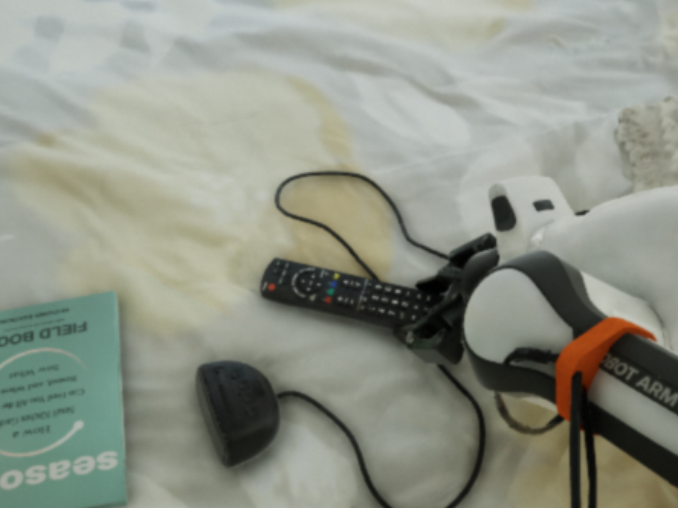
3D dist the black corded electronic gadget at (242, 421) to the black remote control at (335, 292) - 186 mm
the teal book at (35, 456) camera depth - 720 mm
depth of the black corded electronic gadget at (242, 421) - 721 mm
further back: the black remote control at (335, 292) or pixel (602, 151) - pixel (602, 151)
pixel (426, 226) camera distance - 933 mm
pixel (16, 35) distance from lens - 1110 mm
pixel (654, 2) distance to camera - 1168 mm
